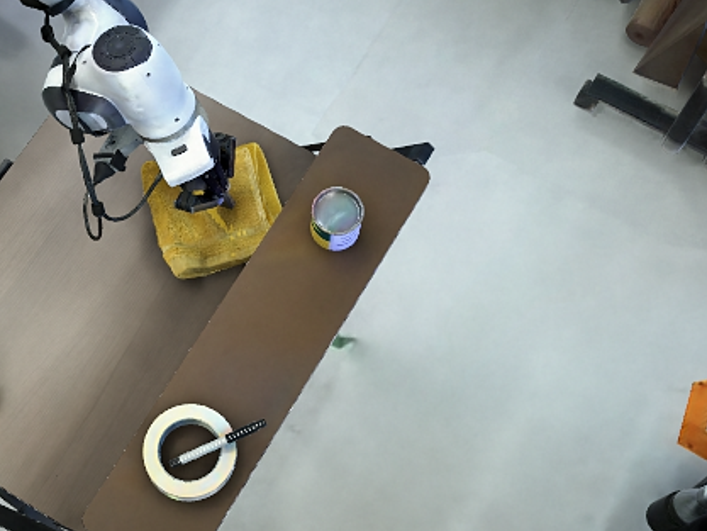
From the camera's viewpoint, the farther of point x=385, y=357 and point x=116, y=519 is point x=385, y=357.
The distance from the camera to point x=662, y=326 comes out to 8.2 feet.
Looking at point x=663, y=224 and point x=85, y=306, the camera sits closer to point x=85, y=306.
Seen from the camera, point x=606, y=202 lies at a depth of 8.5 feet.
Looking through the camera, point x=648, y=268 is about 8.4 feet away.
Measured in 3D, the distance from point x=606, y=202 to point x=85, y=306 is 4.2 feet.
